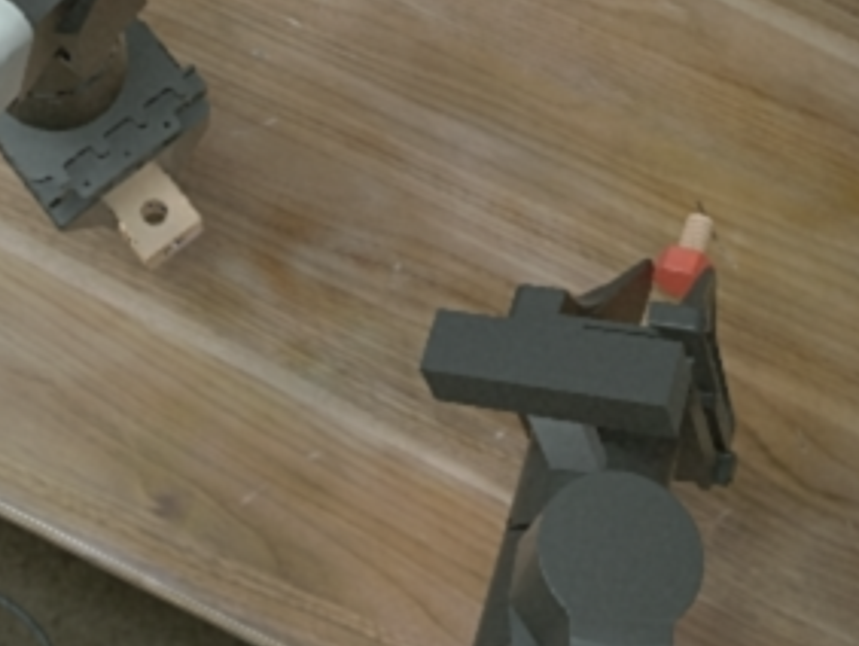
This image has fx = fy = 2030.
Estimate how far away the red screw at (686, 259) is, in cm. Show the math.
Physical size ≈ 3.5 cm
Edges: (663, 289), (712, 229)
Size in pixels = sqrt((712 - 663)^2 + (289 - 229)^2) = 77 px
Depth = focal length * physical size / size in pixels = 2030 * 3.5 / 77 = 92.3 cm
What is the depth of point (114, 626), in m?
1.76
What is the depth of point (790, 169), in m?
1.01
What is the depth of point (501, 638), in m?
0.74
